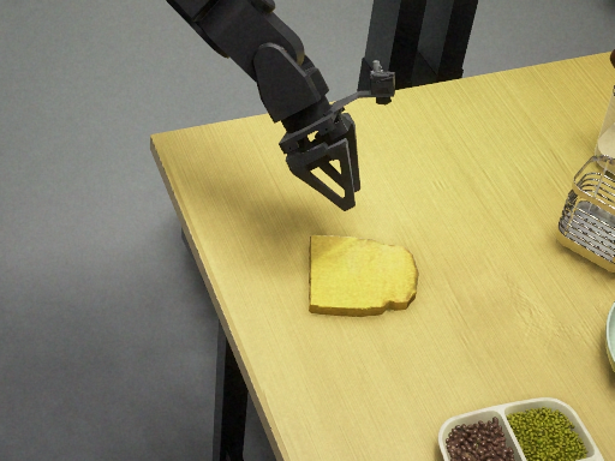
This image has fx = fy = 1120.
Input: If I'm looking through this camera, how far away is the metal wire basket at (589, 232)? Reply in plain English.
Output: 1.37 meters, roughly.
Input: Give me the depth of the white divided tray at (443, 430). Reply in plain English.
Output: Estimated at 1.15 meters.
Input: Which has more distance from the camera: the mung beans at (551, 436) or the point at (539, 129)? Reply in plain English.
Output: The point at (539, 129) sits farther back.
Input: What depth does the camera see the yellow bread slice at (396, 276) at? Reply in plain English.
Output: Looks like 1.29 meters.
